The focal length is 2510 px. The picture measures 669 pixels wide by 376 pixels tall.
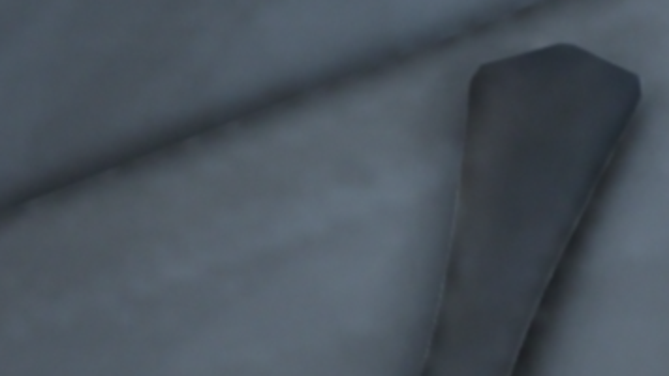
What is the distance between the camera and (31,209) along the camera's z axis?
297 mm

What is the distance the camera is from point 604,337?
0.270 m

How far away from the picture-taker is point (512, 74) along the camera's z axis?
1.012ft

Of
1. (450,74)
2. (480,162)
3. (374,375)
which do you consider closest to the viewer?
(374,375)

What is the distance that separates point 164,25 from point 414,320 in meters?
0.049

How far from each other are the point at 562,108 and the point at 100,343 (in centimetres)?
6.4

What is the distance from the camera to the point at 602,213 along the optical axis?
0.289 meters

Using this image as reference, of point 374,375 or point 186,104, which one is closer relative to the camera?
point 374,375

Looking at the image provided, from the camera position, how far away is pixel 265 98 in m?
0.311

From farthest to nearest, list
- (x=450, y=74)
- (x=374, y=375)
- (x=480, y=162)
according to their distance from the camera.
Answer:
1. (x=450, y=74)
2. (x=480, y=162)
3. (x=374, y=375)

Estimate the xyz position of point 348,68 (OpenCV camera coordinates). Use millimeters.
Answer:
(2, -15, 316)

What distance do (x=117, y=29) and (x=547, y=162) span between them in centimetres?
5.2

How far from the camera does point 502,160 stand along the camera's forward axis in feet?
0.957

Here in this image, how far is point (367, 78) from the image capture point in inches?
12.40

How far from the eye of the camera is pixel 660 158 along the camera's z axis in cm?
29.7

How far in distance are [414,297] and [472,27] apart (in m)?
0.057

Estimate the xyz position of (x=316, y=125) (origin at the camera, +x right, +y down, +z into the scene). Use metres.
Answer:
(-0.002, -0.008, 0.307)

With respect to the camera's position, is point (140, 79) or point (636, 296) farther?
point (140, 79)

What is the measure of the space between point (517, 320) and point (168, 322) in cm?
4.0

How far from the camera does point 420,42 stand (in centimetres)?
32.0

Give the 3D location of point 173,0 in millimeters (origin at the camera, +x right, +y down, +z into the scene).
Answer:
(-19, -22, 296)

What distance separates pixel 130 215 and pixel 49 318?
0.020m
